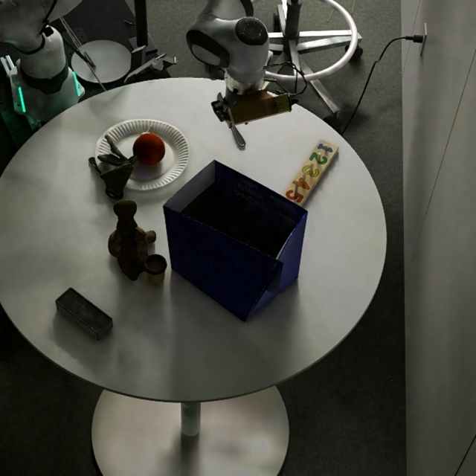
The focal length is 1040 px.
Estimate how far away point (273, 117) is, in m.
2.576
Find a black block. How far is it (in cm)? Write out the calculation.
Location: (94, 327)
Opposite edges: (60, 295), (107, 331)
Size in the image = sqrt((107 - 60)^2 + (331 - 295)^2) = 59 px
Actual size ≈ 13.0 cm
Distance from the camera = focal length * actual size / size in the image = 1040 * 13.0 / 59 = 229.2 cm
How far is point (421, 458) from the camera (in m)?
2.945
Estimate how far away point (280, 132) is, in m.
2.547
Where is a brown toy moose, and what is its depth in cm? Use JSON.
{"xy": [132, 255], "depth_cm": 223.5}
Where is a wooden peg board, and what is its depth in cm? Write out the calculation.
Location: (320, 152)
Opposite edges: (302, 165), (320, 177)
Size in the image = sqrt((320 - 302)^2 + (177 - 165)^2) = 22 px
Actual size ≈ 5.2 cm
Distance from the camera = focal length * actual size / size in the image = 1040 * 5.2 / 22 = 245.8 cm
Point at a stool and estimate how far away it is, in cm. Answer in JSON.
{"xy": [289, 33], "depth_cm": 391.9}
